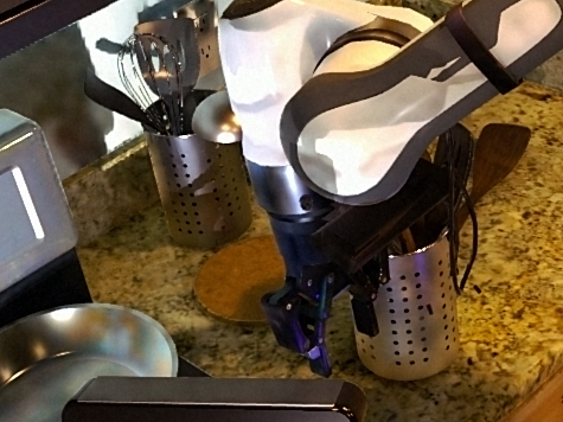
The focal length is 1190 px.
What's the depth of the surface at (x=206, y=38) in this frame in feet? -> 5.5 feet
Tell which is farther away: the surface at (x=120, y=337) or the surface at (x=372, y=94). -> the surface at (x=120, y=337)
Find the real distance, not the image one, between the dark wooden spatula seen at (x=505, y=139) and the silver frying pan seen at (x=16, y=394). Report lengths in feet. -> 2.5 feet
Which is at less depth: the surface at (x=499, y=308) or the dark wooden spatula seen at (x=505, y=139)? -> the surface at (x=499, y=308)
